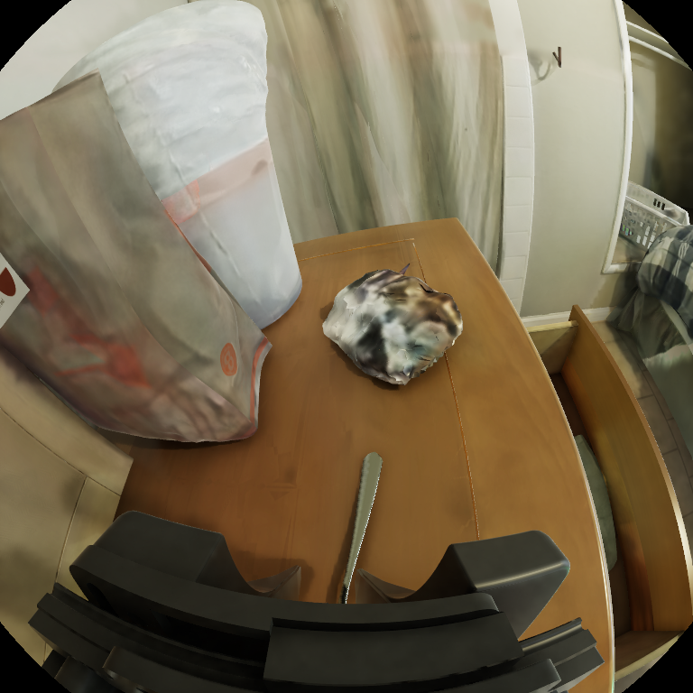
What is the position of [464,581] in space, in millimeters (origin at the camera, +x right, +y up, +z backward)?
(17, -34, -32)

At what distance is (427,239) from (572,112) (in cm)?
98.4

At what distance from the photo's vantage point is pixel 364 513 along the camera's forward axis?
171mm

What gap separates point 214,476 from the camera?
21.5 cm

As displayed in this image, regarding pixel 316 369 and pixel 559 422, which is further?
pixel 316 369

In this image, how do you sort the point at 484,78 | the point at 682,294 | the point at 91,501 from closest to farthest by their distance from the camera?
the point at 91,501 → the point at 484,78 → the point at 682,294

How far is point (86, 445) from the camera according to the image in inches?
7.46

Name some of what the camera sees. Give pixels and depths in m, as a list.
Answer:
- paper bag (166,358): 0.175 m
- crumpled wrapper (385,323): 0.249 m

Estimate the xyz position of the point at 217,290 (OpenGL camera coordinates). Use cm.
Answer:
(-9.5, 4.1, -20.7)

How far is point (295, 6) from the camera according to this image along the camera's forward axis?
43.4cm

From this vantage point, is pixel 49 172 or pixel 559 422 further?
pixel 559 422

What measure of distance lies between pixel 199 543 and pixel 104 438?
274mm

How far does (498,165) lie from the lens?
762 mm

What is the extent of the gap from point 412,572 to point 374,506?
5.1 cm

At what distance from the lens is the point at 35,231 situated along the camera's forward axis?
81 mm

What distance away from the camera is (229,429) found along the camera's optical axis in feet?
0.694

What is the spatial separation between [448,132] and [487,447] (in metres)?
0.868

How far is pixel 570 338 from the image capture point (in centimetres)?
40.9
